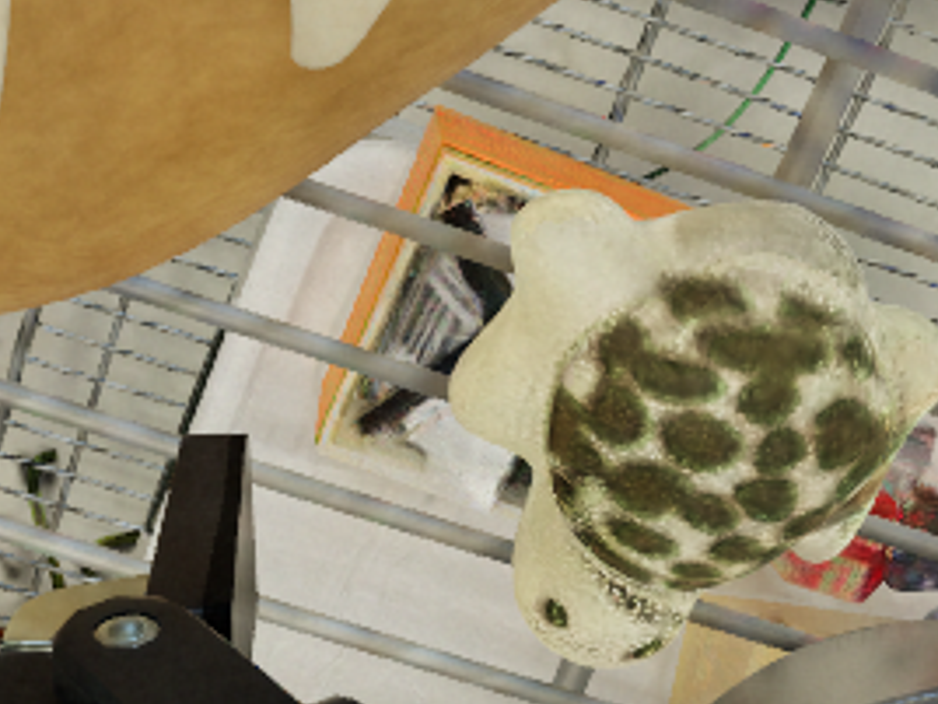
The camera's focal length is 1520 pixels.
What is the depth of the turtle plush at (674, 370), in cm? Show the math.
Real span ≈ 5.2 cm
Endpoints: (574, 189), (778, 556)
Span in the image = sqrt((778 - 574)^2 + (556 - 189)^2) = 420 px
Depth = focal length * real span / span in the image = 1520 * 5.2 / 420 = 18.8 cm
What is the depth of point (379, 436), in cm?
60.6
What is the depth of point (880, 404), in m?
0.18
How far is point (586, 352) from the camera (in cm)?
17.5
